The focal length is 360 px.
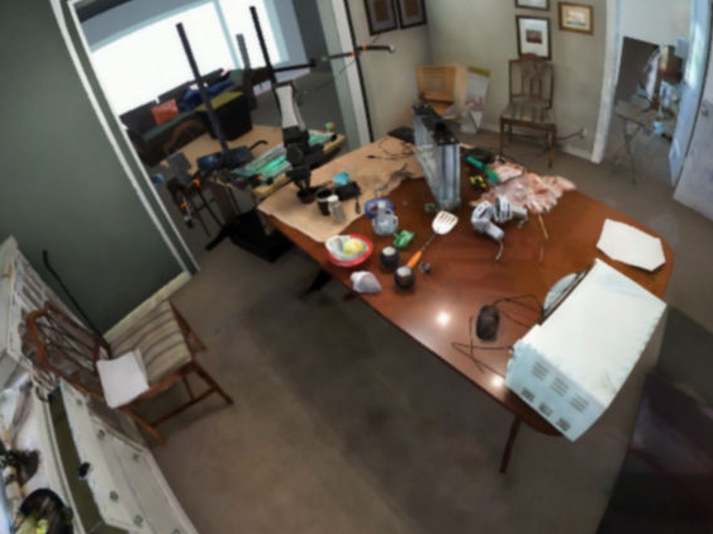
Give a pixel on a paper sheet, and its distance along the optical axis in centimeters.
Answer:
[126, 371], 133.2 centimeters

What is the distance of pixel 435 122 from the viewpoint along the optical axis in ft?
3.819

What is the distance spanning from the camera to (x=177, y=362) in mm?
1356

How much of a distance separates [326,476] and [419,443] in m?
0.431

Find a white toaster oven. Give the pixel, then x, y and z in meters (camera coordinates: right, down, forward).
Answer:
(612, 316), at (0.546, 0.103, 0.621)

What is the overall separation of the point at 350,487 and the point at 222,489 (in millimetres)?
602

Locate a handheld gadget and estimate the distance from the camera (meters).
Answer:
(497, 232), 1.109 meters

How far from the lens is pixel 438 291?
1020mm

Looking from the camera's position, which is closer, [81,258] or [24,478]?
[24,478]

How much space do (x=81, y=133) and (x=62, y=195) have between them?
0.381 m

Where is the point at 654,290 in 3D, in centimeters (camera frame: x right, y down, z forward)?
(95.5, 6.9, 86.5)

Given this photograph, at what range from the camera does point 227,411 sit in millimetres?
1646

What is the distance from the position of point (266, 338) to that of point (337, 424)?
684 mm

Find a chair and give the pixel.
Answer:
[160,358]

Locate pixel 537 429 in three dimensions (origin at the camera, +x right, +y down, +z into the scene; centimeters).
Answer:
(41.7, 36.7, 68.5)

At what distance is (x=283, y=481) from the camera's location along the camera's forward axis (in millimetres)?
1355

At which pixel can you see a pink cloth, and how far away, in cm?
(532, 186), 128.6 cm

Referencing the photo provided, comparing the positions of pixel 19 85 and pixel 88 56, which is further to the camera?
pixel 88 56

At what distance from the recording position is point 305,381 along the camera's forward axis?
5.649ft

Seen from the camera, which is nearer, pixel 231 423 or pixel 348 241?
pixel 348 241

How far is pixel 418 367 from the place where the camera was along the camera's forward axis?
1678 millimetres

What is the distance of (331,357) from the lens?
5.920 ft
